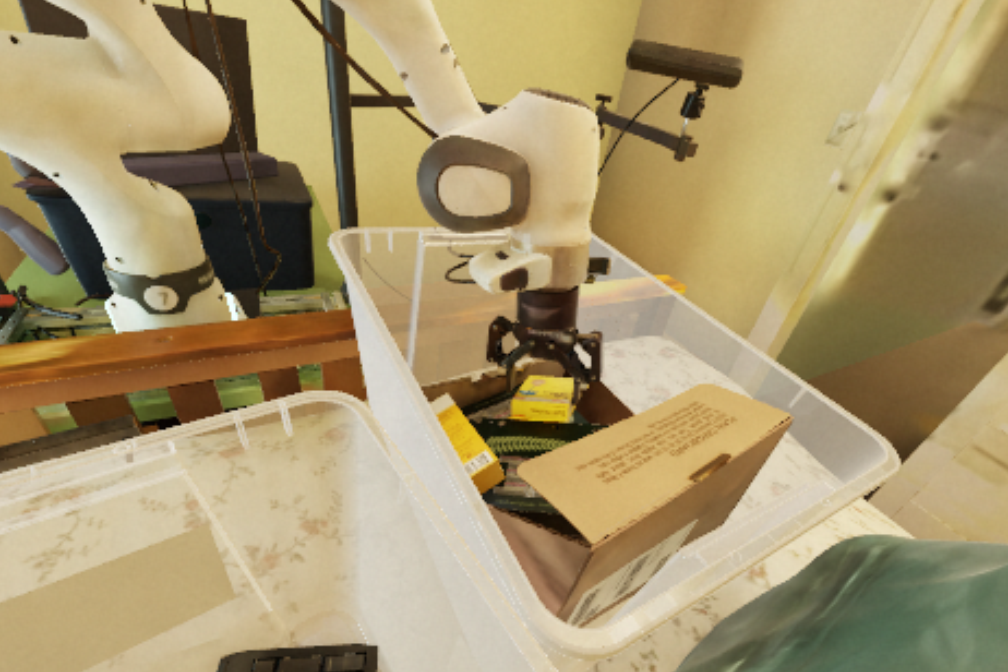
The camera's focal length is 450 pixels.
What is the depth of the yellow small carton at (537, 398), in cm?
61.3
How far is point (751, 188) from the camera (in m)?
1.89
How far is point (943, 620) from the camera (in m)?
0.21
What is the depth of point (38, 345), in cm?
51.6
